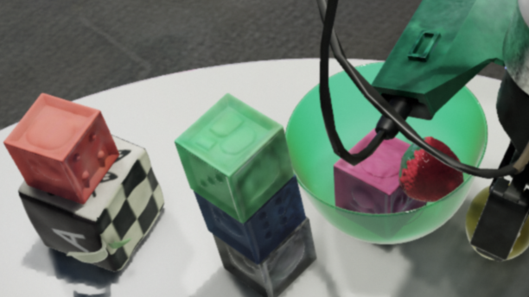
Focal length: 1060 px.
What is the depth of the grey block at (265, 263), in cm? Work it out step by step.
True size: about 7.2 cm
Endpoints: (227, 270), (316, 254)
Apparent size = sqrt((316 - 227)^2 + (270 - 254)^2) = 90 px
Distance from the camera = focal length * true size / apparent size = 1060 * 7.2 / 90 = 84.8 cm
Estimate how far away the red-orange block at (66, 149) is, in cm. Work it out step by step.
True size: about 7.4 cm
Endpoints: (22, 118), (104, 176)
Apparent size = sqrt((104 - 22)^2 + (176 - 118)^2) = 100 px
Distance from the camera = focal length * true size / apparent size = 1060 * 7.4 / 100 = 78.4 cm
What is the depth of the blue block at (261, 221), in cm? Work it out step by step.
True size: about 7.4 cm
Endpoints: (208, 230), (304, 214)
Apparent size = sqrt((304 - 208)^2 + (230 - 214)^2) = 97 px
Distance from the camera = focal length * true size / apparent size = 1060 * 7.4 / 97 = 80.9 cm
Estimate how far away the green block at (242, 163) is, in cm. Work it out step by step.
True size: about 7.4 cm
Endpoints: (199, 118), (273, 195)
Apparent size = sqrt((273 - 199)^2 + (195 - 118)^2) = 107 px
Distance from the camera = focal length * true size / apparent size = 1060 * 7.4 / 107 = 73.3 cm
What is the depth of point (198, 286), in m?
0.84
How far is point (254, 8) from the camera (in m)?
2.10
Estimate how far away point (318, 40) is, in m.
2.03
